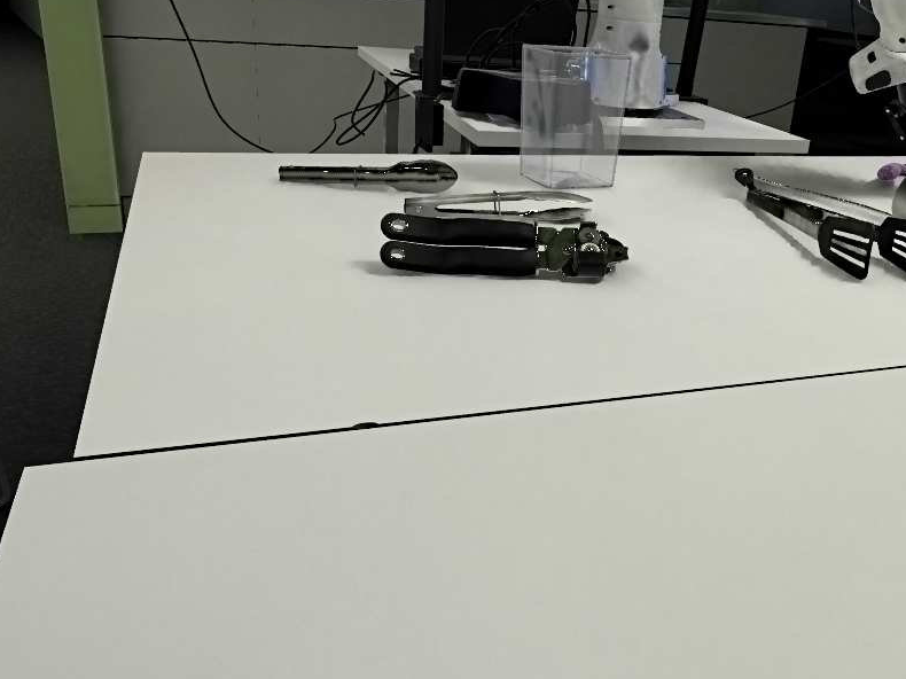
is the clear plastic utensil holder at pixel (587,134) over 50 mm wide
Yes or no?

yes

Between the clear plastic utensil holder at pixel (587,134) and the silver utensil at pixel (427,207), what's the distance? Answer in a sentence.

The distance separating the clear plastic utensil holder at pixel (587,134) and the silver utensil at pixel (427,207) is roughly 261 mm.

